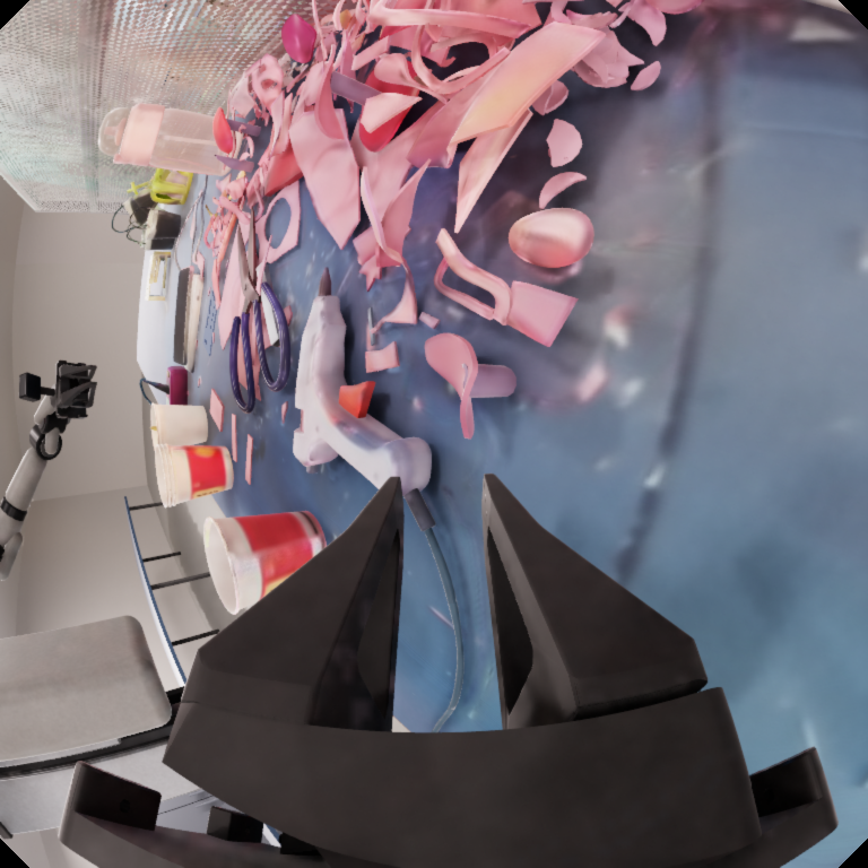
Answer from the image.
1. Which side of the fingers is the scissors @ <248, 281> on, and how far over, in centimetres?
Something like 17.7 centimetres left.
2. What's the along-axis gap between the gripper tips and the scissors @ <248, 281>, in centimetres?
27.4 centimetres ahead.
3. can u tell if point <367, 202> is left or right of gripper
Left, as far as I can tell.
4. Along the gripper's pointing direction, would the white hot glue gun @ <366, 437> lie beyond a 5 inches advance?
No.
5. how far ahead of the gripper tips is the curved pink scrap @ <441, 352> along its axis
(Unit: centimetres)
It's 7.8 centimetres.
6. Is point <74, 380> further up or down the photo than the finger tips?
Point <74, 380> is further up in the photo.
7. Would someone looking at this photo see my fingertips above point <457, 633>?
Yes.
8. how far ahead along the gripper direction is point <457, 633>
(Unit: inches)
About 0.5 inches.
